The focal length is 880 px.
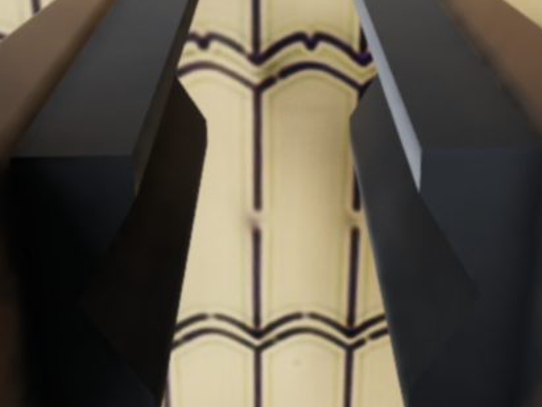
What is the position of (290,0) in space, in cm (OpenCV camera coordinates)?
(0.3, -3.2, 13.6)

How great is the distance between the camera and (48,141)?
0.187 feet

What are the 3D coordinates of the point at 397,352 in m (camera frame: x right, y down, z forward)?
(0.010, 0.011, 0.069)

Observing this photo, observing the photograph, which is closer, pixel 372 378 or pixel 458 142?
pixel 458 142

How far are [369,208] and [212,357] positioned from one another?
85 millimetres

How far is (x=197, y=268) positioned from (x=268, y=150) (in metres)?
0.026

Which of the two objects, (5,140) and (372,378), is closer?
(5,140)

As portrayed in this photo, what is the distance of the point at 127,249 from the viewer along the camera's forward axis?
0.232 feet

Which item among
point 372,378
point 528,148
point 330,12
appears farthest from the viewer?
point 372,378

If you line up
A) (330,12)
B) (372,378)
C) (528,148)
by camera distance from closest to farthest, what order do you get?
(528,148)
(330,12)
(372,378)

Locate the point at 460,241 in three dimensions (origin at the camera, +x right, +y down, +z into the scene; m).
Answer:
(0.012, 0.002, 0.057)

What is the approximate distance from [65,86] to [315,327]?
0.104 m

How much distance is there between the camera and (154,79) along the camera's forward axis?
0.068m

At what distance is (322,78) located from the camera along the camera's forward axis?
142 mm

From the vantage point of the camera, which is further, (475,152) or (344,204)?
(344,204)

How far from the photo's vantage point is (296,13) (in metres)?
0.137

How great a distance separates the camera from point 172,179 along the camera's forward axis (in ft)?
0.290

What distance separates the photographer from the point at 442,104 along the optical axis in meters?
0.061

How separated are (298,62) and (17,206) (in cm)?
9.0

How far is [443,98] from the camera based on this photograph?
0.205 feet

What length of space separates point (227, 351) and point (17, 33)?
0.098 metres

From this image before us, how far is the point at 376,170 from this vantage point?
9.1 cm

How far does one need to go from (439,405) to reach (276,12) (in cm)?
8.7
